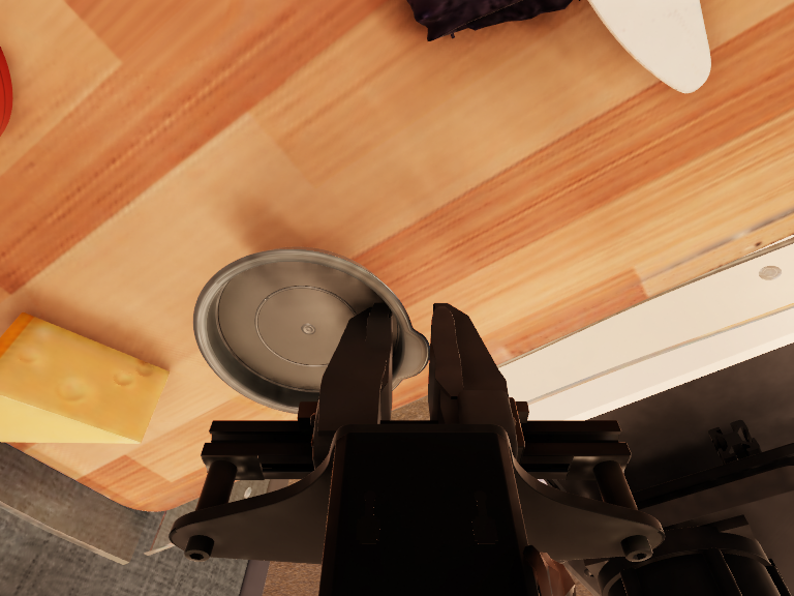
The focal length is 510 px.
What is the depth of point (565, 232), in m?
0.177
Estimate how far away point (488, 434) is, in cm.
8.3
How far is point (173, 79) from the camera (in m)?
0.146
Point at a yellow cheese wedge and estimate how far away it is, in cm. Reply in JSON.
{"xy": [101, 379], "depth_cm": 19.9}
